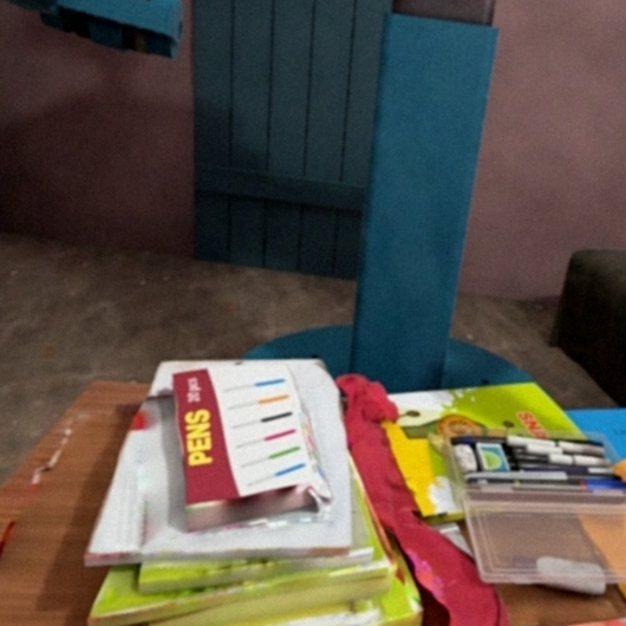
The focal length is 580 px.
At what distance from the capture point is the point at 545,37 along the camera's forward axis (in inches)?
71.15

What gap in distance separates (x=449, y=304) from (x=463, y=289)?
146.9 cm

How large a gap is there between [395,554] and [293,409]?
0.129 m

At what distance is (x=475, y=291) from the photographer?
2196 mm

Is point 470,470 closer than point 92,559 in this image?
No

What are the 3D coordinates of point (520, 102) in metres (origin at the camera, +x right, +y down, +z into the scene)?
(0.722, -0.737, 1.901)

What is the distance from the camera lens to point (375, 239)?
2.565 feet

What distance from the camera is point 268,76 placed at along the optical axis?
2027 millimetres

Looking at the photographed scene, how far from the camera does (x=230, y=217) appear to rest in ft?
7.401

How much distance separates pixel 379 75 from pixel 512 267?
1.584m

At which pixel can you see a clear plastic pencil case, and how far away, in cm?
(558, 550), 41.0 cm

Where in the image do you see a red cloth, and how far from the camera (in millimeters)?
(471, 621), 363 millimeters

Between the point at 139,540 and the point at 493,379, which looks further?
the point at 493,379

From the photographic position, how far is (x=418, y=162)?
728 mm

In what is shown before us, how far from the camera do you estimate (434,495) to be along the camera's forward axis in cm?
48.6

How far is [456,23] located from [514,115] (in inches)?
55.86

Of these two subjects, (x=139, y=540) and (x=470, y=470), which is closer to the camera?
(x=139, y=540)

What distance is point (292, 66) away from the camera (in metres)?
1.997

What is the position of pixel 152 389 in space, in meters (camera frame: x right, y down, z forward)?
(-0.130, 0.063, 0.529)
